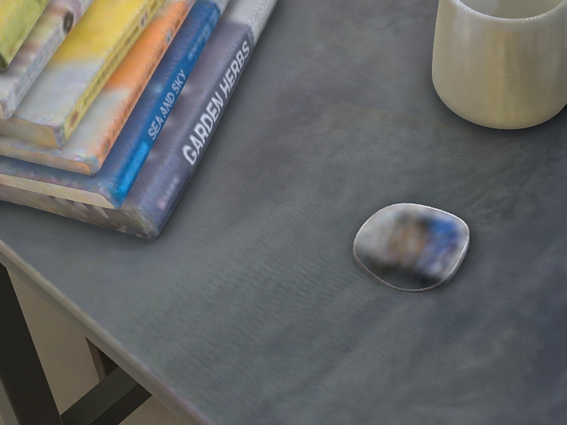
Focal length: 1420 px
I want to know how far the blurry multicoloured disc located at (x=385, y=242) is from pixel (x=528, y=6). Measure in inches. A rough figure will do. 8
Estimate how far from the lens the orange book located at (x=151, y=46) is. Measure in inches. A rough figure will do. 35
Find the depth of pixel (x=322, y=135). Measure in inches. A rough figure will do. 35
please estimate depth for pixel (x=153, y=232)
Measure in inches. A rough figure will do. 33
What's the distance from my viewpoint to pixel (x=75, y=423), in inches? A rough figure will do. 54
